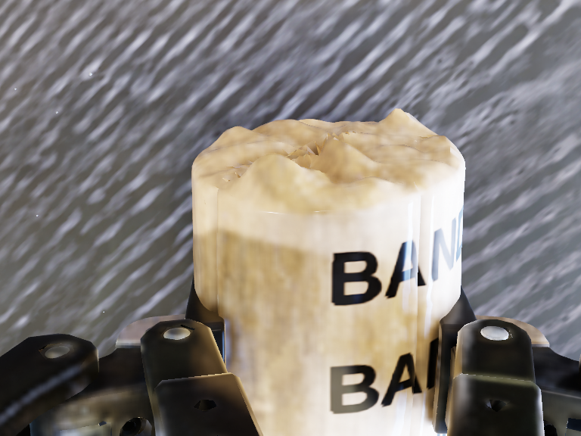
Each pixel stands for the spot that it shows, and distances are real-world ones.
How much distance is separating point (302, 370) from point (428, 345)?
2.3 centimetres

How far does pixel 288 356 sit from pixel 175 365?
0.02 meters

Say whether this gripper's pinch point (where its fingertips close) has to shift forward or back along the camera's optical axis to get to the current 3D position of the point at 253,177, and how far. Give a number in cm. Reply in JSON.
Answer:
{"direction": "back", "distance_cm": 4.8}

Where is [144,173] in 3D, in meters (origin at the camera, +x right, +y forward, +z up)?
(-0.036, 0.219, 0.011)

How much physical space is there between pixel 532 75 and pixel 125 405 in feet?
0.42

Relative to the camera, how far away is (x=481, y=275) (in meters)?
0.23

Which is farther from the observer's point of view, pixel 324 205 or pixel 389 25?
pixel 389 25

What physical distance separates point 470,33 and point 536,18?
16 millimetres

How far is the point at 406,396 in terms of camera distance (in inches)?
6.09

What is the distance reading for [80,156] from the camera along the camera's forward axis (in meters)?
0.22

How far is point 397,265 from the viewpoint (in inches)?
5.69

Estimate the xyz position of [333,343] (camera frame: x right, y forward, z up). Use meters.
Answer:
(0.007, 0.146, -0.021)

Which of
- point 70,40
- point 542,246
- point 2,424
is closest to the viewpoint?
point 2,424

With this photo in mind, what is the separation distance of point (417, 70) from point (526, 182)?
0.04 m

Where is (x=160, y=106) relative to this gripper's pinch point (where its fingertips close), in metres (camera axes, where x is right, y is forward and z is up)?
(-0.038, 0.022, 0.043)

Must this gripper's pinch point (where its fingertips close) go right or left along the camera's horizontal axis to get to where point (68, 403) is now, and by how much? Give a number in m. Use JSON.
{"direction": "left", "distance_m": 0.041}

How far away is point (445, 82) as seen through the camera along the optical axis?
212mm

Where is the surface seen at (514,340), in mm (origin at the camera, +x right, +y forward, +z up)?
(36, 142, -20)

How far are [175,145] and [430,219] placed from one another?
0.293 ft

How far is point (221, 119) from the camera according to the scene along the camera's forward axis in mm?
215

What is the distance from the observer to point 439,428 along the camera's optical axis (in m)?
0.16

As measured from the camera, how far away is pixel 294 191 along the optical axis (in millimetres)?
140

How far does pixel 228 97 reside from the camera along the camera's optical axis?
21.3 centimetres

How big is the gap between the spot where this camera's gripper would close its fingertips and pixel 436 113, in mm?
56

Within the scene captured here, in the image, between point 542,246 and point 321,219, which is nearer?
point 321,219

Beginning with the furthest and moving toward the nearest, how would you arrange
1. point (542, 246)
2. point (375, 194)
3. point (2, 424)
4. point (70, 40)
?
point (542, 246) → point (70, 40) → point (375, 194) → point (2, 424)

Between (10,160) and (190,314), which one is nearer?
(190,314)
